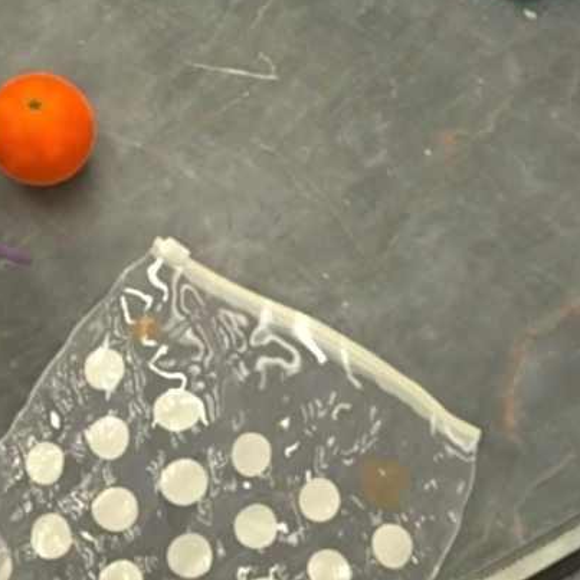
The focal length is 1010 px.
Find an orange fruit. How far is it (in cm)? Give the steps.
Position in the image: (55, 114)
Edges: (39, 73), (39, 183)
Span in pixels = 183 - 73 = 110 px
Real span ≈ 7.4 cm
Distance from the camera = focal length × real span / span in pixels = 1010 × 7.4 / 110 = 67.9 cm
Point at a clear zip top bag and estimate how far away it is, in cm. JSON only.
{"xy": [213, 566], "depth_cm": 62.8}
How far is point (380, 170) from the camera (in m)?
0.738
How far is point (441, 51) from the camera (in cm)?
76.6
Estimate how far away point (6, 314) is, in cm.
70.5
